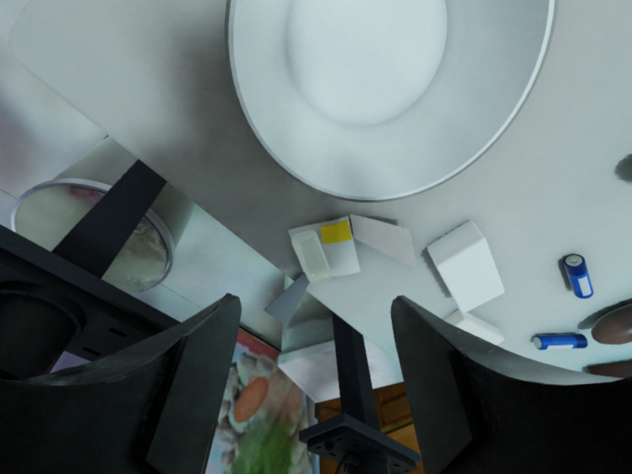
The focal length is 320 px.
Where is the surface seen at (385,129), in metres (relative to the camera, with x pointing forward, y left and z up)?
(0.182, -0.041, 0.062)

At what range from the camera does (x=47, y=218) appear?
53.2 cm

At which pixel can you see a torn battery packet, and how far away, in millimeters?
(331, 245), 242 millimeters

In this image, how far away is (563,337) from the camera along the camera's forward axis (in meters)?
0.327

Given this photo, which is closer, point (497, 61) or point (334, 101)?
point (497, 61)

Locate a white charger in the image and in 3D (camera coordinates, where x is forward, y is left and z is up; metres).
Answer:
[466,266], at (0.233, -0.110, -0.021)

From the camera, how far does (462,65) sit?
0.507 feet

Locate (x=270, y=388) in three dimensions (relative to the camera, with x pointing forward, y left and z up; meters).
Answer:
(1.062, 0.146, -0.485)

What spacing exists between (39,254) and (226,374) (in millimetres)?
206

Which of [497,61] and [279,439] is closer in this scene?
[497,61]

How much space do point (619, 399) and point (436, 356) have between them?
54 millimetres

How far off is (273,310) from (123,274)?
19.13 inches

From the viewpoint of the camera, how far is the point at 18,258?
0.764 feet

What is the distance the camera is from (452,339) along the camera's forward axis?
0.089 meters

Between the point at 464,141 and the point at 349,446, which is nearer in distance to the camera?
the point at 464,141

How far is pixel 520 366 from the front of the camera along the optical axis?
0.070 m

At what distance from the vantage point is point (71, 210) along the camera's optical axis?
1.718 ft

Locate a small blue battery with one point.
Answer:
(581, 272)

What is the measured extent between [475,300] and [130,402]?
9.93 inches

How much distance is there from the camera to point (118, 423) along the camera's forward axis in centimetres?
6.5
